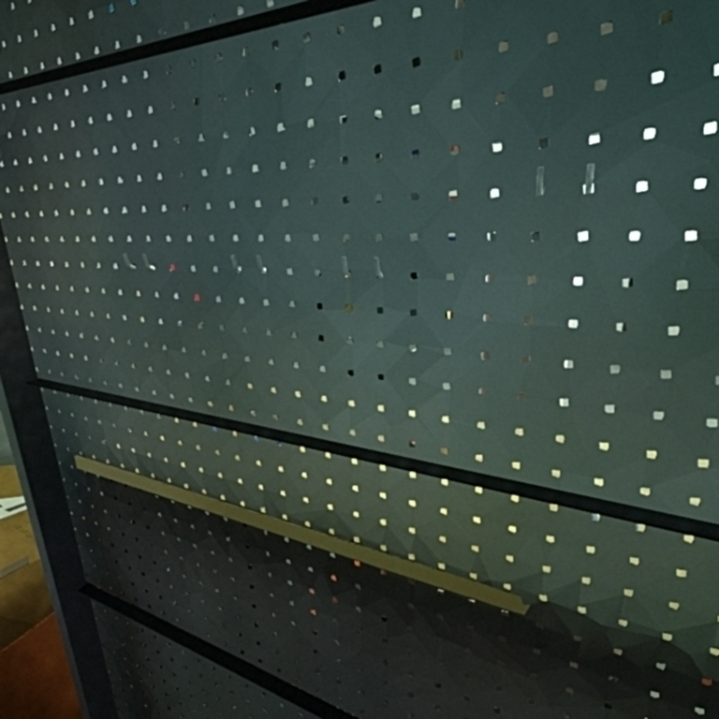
Checking the spot at pixel <3, 194> against the spot at pixel <473, 524>, the farther from the camera turns out to be the spot at pixel <3, 194>.
Between the spot at pixel <233, 93> and the spot at pixel <473, 524>, the distance is 360 mm.
The camera sees the spot at pixel <466, 4> at a depth of 253 mm.
Looking through the camera, the spot at pixel <627, 635> is about 310 mm away.
Measured from the camera, the spot at pixel <322, 515> is 406 mm away.
In this image, the depth of the spot at pixel <233, 93> is roughly 333 mm.
The spot at pixel <159, 201> appears at a camera distance of 392 mm.
The 3D distance between the spot at pixel <159, 201> and the spot at pixel <322, 515> comes to 305 mm.
